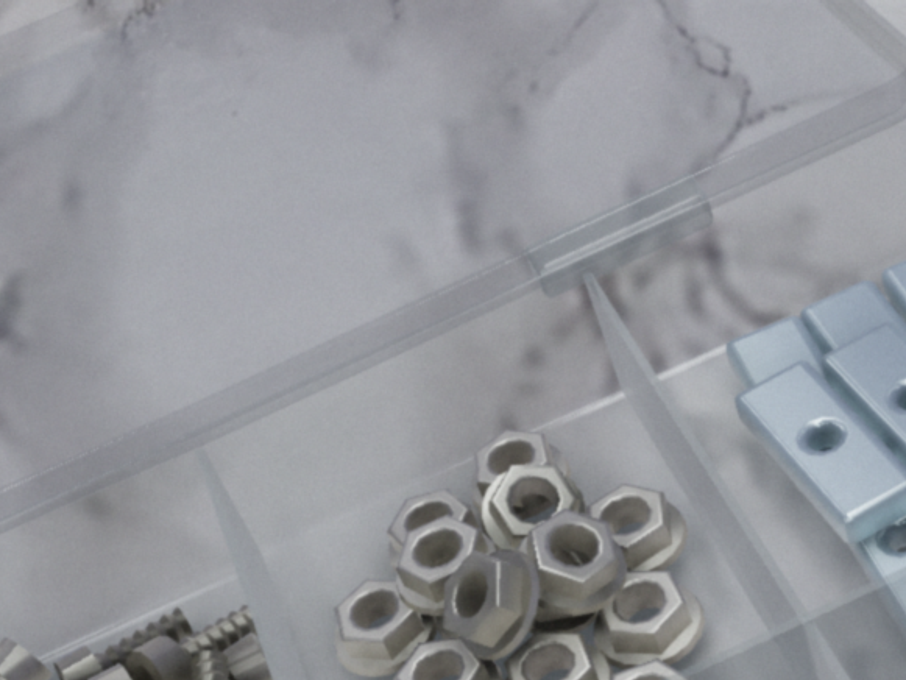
1. How wide should I open the fingers to get around the slot nut at (850, 498)?
10 mm.
2. Could you tell me how far apart the slot nut at (850, 498) and the loose flange nuts at (573, 580) really are?
A. 14 mm
B. 31 mm
C. 20 mm
D. 9 mm
B
3. How much distance separates the camera from the slot nut at (850, 498)?
A. 465 mm
B. 218 mm
C. 48 mm
D. 102 mm
B
